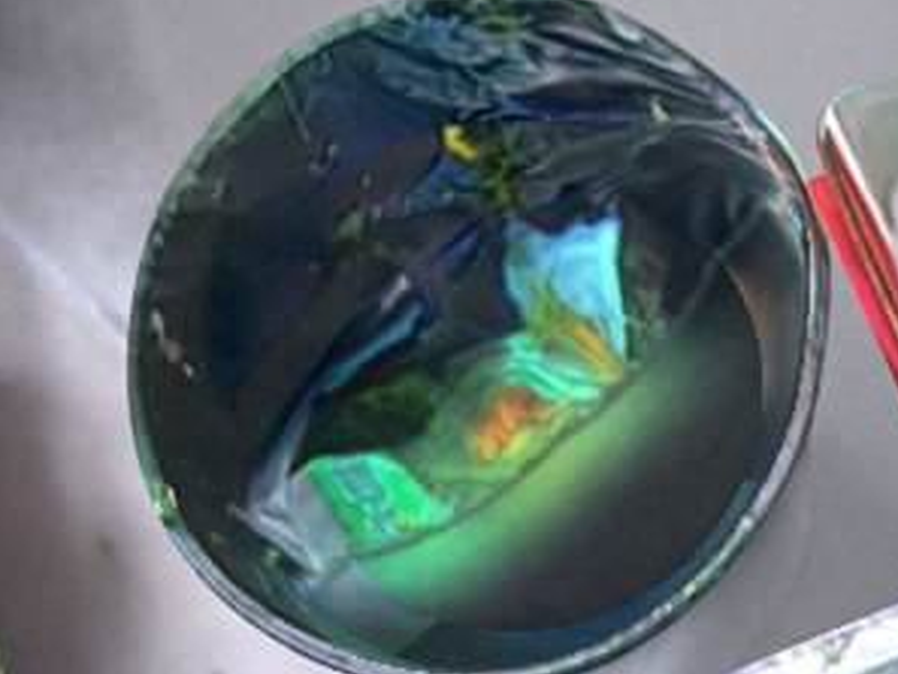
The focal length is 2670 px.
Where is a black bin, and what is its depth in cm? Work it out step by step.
Pixel: (373, 451)
Endpoints: (133, 303), (821, 376)
Apparent size = √((821 − 133)² + (376 − 303)²) = 692 px
True size ≈ 47.1 cm
Depth = focal length × true size / apparent size = 2670 × 47.1 / 692 = 181.7 cm
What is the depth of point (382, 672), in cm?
175.3
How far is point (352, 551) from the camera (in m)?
1.968
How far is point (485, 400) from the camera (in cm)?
200.2
